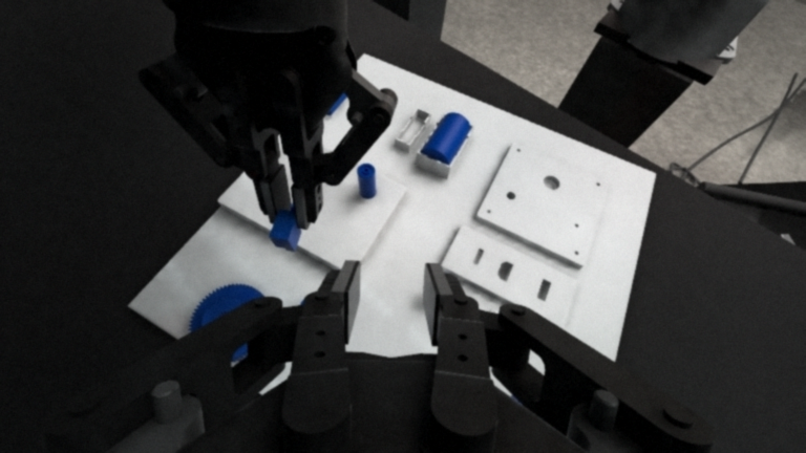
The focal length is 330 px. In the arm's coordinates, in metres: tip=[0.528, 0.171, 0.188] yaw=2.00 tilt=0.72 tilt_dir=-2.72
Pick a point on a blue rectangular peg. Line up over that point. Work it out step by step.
Blue rectangular peg: at (288, 229)
Spot straight below the gripper: (388, 334)
Gap right in the picture ≈ -0.067 m
Gap up in the picture ≈ 0.050 m
Picture right, in the arm's axes = (cos(yaw), sin(yaw)) = (cos(2.00), sin(2.00)) = (-0.416, 0.909)
Picture up, in the arm's axes = (-sin(yaw), cos(yaw)) = (-0.909, -0.416)
Move = gap right × picture right + gap up × picture up = -0.067 × (-0.416, 0.909) + 0.050 × (-0.909, -0.416) = (-0.018, -0.082) m
Target = tip + move = (0.528, 0.171) + (-0.018, -0.082) = (0.510, 0.089) m
Length of the move = √((-0.018)² + (-0.082)²) = 0.084 m
Already lined up (within 0.02 m)? 0.084 ≥ 0.02, so no
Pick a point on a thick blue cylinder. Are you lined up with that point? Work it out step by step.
Thick blue cylinder: at (442, 136)
Spot straight below the gripper: (388, 334)
Gap right in the picture ≈ 0.048 m
Gap up in the picture ≈ 0.190 m
Picture right, in the arm's axes = (cos(yaw), sin(yaw)) = (cos(2.00), sin(2.00)) = (-0.416, 0.909)
Picture up, in the arm's axes = (-sin(yaw), cos(yaw)) = (-0.909, -0.416)
Move = gap right × picture right + gap up × picture up = 0.048 × (-0.416, 0.909) + 0.190 × (-0.909, -0.416) = (-0.193, -0.035) m
Target = tip + move = (0.528, 0.171) + (-0.193, -0.035) = (0.335, 0.136) m
Length of the move = √((-0.193)² + (-0.035)²) = 0.196 m
Lined up (within 0.02 m)? 0.196 ≥ 0.02, so no
